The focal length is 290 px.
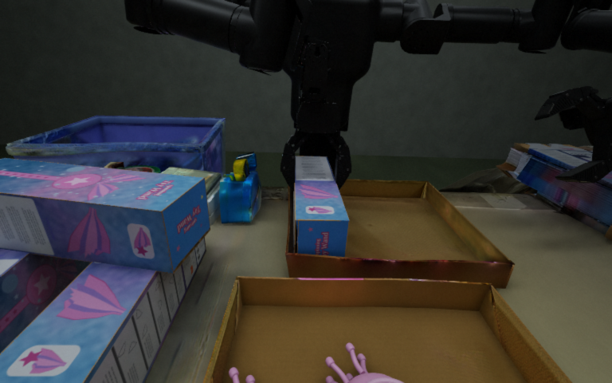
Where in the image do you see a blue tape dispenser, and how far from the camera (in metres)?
[244, 179], 0.632 metres

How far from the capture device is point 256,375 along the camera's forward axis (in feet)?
1.092

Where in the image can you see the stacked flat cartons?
[559, 155]

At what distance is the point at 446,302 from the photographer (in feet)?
1.412

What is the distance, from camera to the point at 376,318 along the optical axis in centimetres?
41.3

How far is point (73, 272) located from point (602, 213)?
1.074 metres

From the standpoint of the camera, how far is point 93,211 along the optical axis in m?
0.323

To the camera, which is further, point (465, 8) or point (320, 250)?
point (465, 8)

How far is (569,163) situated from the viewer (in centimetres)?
75.9

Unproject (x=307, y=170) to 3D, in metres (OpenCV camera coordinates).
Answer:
(0.004, -0.047, 0.642)

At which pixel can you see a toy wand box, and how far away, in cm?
(315,237), 46.0 cm

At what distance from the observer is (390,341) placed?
0.380m

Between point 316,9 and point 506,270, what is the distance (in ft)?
2.278

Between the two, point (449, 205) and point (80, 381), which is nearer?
point (80, 381)

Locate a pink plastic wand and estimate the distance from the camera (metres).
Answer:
(358, 379), 0.285 metres

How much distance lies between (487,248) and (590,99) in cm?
30.8

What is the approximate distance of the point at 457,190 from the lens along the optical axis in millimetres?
1426

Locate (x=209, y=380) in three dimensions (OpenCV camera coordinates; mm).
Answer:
(-95, 186, 284)

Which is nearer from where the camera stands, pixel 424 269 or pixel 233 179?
pixel 424 269

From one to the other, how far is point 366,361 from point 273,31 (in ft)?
1.616

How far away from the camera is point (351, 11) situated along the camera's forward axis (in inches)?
27.86
